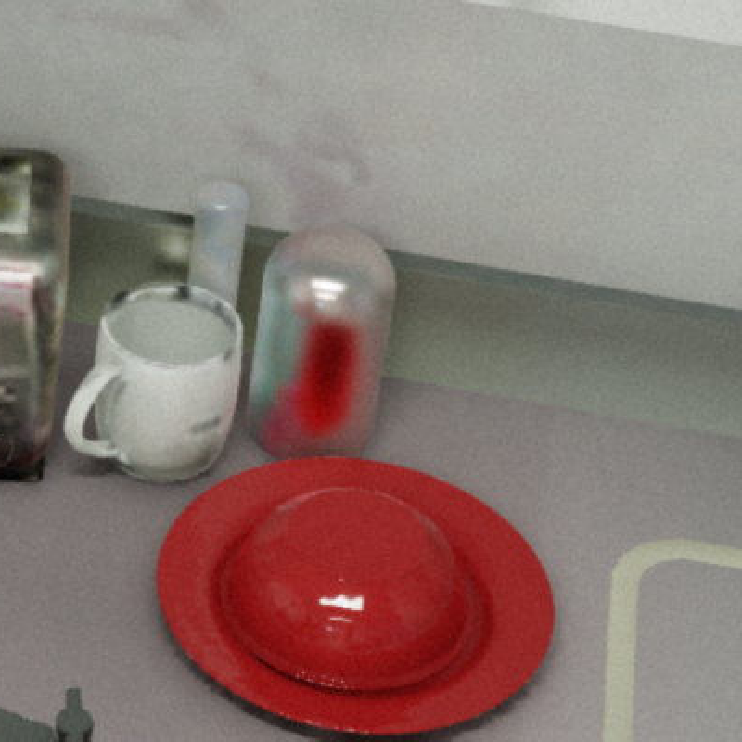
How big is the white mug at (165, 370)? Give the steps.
Real span ≈ 13.7 cm
Opposite edges: (129, 474), (195, 286)
Span in the image = √((195 − 129)² + (474 − 286)²) = 199 px
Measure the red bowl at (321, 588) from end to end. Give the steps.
Real span ≈ 16.2 cm
Opposite edges: (218, 589), (469, 589)
Span in the image = 469 − 218 = 251 px
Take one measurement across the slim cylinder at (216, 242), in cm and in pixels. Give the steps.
Real span ≈ 3.4 cm
Opposite edges: (193, 240), (242, 246)
Span in the image = √((242 − 193)² + (246 − 240)²) = 49 px
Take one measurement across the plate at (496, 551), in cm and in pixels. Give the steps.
Real span ≈ 25.9 cm
Opposite edges: (159, 556), (552, 635)
Span in the image = √((552 − 159)² + (635 − 556)²) = 401 px
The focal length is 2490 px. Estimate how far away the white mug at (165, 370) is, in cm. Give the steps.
Distance = focal length × real span ÷ span in the image = 2490 × 13.7 ÷ 199 = 171.4 cm
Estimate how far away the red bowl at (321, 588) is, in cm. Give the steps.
Distance = focal length × real span ÷ span in the image = 2490 × 16.2 ÷ 251 = 160.7 cm
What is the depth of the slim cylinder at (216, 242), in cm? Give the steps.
Distance = focal length × real span ÷ span in the image = 2490 × 3.4 ÷ 49 = 172.8 cm
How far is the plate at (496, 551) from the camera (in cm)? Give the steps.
Distance = focal length × real span ÷ span in the image = 2490 × 25.9 ÷ 401 = 160.8 cm
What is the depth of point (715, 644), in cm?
163.8
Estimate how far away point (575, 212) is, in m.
1.74
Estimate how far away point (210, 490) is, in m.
1.67
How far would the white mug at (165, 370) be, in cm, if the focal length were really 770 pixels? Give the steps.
Distance = focal length × real span ÷ span in the image = 770 × 13.7 ÷ 199 = 53.0 cm
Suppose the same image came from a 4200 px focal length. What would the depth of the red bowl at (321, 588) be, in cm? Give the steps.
Distance = focal length × real span ÷ span in the image = 4200 × 16.2 ÷ 251 = 271.1 cm
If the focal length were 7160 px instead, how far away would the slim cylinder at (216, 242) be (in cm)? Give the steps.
Distance = focal length × real span ÷ span in the image = 7160 × 3.4 ÷ 49 = 496.8 cm
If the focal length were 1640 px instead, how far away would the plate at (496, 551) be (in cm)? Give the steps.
Distance = focal length × real span ÷ span in the image = 1640 × 25.9 ÷ 401 = 105.9 cm
